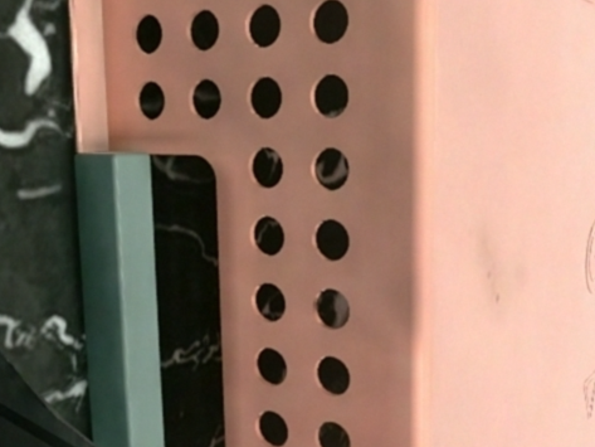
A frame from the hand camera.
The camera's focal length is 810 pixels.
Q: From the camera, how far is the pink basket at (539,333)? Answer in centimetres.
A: 22.3 cm.
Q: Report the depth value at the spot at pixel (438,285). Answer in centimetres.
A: 16.4 cm.
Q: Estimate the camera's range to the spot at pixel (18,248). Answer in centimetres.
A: 18.0 cm.
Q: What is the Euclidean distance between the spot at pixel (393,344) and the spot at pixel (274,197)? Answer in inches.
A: 1.6 in.
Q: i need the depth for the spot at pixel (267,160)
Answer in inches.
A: 10.0 in.
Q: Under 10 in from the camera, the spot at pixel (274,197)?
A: Yes.
